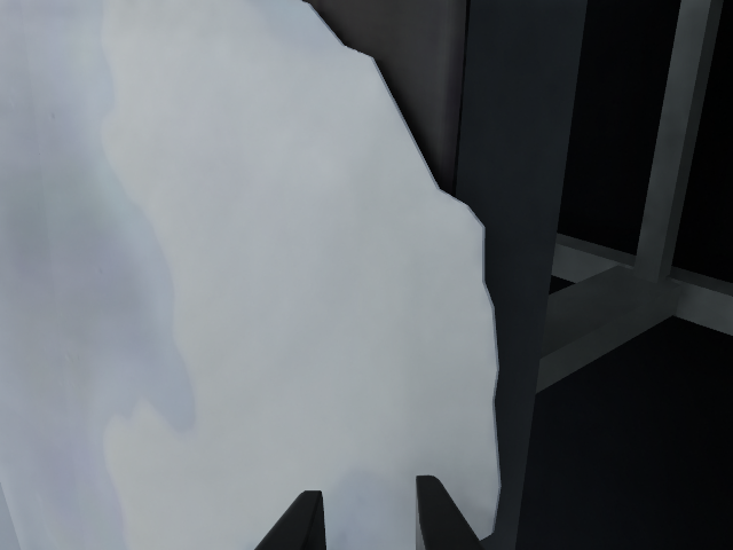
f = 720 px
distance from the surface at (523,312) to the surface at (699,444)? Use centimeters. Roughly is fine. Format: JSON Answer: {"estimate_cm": 86}
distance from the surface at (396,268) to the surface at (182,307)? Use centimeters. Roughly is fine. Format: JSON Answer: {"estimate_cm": 8}
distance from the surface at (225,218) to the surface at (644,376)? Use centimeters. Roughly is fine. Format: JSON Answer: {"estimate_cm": 87}
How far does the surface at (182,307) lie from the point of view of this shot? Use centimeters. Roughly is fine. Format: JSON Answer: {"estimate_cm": 19}
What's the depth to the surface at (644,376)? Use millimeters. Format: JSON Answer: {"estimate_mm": 931}
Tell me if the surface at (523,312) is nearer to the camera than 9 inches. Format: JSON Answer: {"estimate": true}
